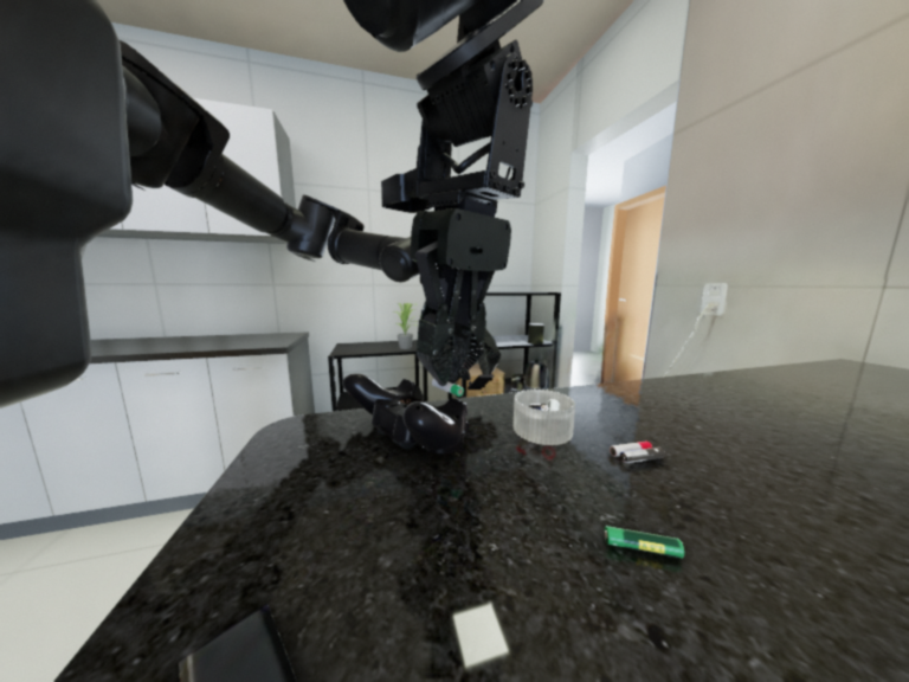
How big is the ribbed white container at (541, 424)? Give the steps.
Physical size ≈ 6.5 cm
Edge pixels: (513, 417), (574, 417)
Apparent size = 574 - 513 = 61 px
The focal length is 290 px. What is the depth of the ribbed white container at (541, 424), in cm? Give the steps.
Depth = focal length * physical size / apparent size = 290 * 6.5 / 61 = 30.9 cm
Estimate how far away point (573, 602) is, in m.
0.16
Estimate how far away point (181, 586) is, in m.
0.17
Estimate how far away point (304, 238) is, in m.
0.63
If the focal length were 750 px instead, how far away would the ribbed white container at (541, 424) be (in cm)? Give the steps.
Depth = focal length * physical size / apparent size = 750 * 6.5 / 61 = 79.9 cm
